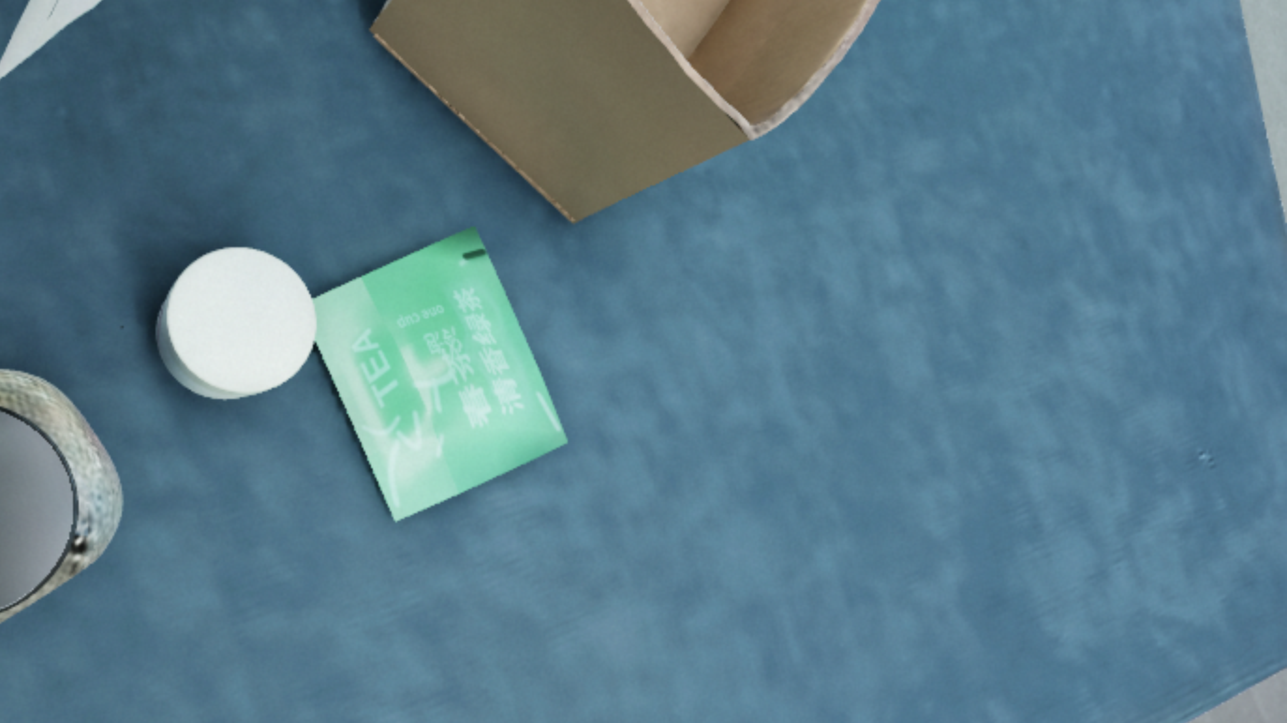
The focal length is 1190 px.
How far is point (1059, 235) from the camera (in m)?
0.684
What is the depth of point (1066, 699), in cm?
66.7
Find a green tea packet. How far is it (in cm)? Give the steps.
Location: (452, 330)
Endpoints: (387, 266), (483, 481)
Span in pixels = √((483 − 387)² + (481 − 266)²) = 235 px
Physical span ≈ 10.1 cm
Depth = focal length × physical span ÷ span in pixels = 1190 × 10.1 ÷ 235 = 51.1 cm
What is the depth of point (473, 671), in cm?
51.8
